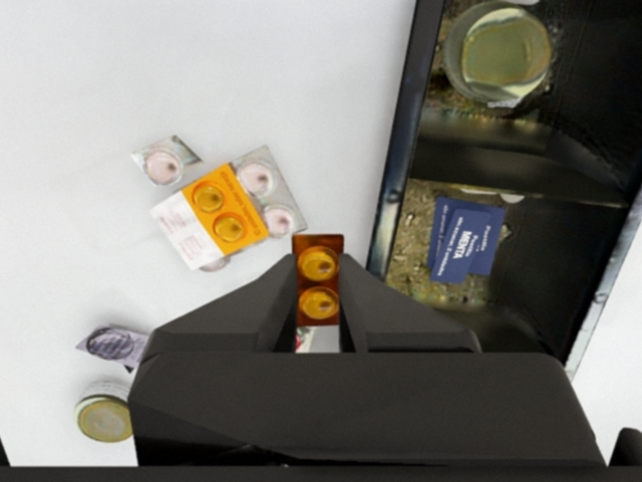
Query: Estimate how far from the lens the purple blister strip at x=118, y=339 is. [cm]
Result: 25.4
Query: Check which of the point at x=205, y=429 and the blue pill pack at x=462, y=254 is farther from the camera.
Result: blue pill pack at x=462, y=254
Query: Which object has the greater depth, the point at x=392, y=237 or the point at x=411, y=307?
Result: point at x=392, y=237
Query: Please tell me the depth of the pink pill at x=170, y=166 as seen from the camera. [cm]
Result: 22.2
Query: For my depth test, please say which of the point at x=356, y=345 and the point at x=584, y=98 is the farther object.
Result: point at x=584, y=98
